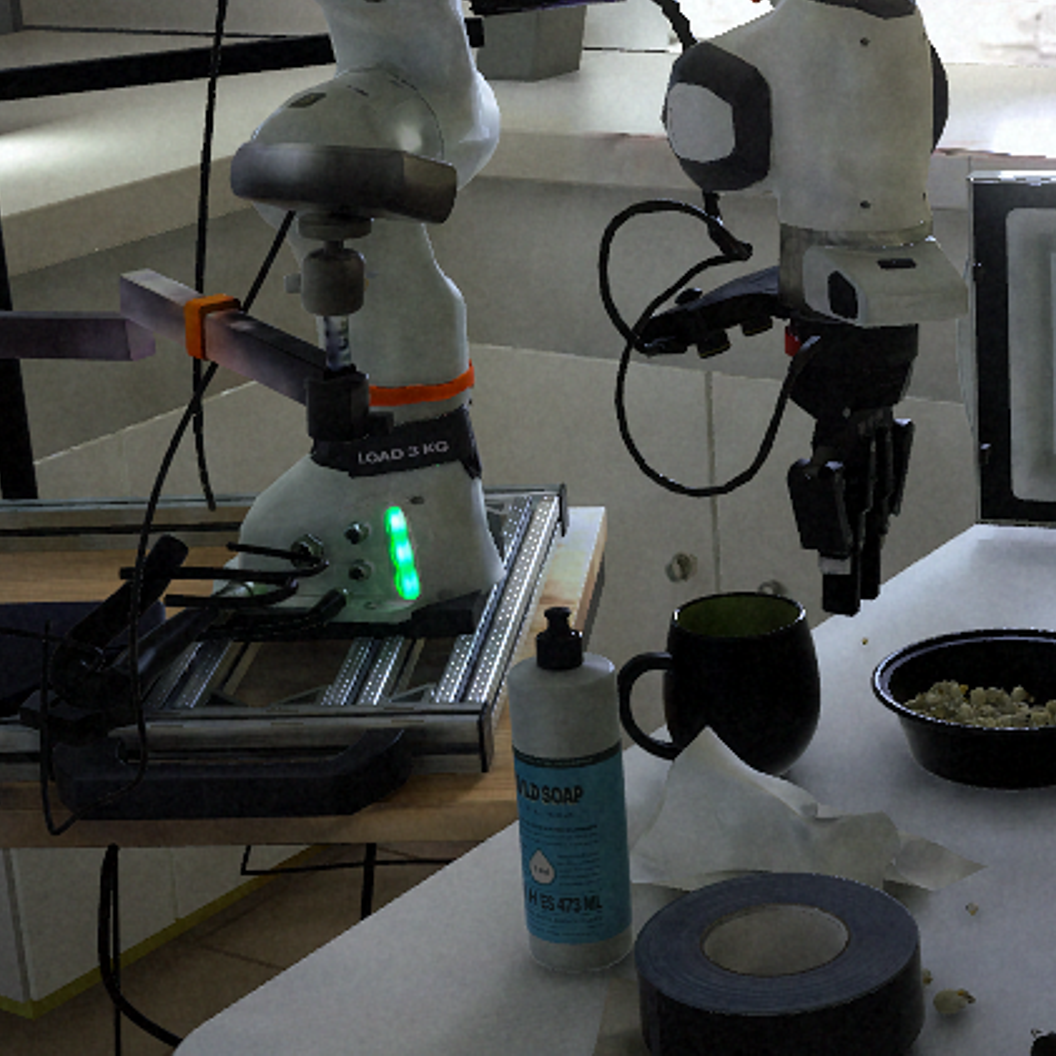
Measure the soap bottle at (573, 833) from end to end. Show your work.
True span ≈ 17.9 cm
Edges: (561, 670), (584, 970)
Span in pixels = sqrt((584 - 561)^2 + (970 - 670)^2) = 301 px
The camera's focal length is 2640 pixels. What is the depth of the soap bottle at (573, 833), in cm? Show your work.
Distance = focal length * true span / span in pixels = 2640 * 17.9 / 301 = 157.0 cm
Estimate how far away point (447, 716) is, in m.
1.789
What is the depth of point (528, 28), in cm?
336.5
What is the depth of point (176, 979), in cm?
314.0
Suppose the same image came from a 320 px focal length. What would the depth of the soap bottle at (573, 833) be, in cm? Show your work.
Distance = focal length * true span / span in pixels = 320 * 17.9 / 301 = 19.0 cm
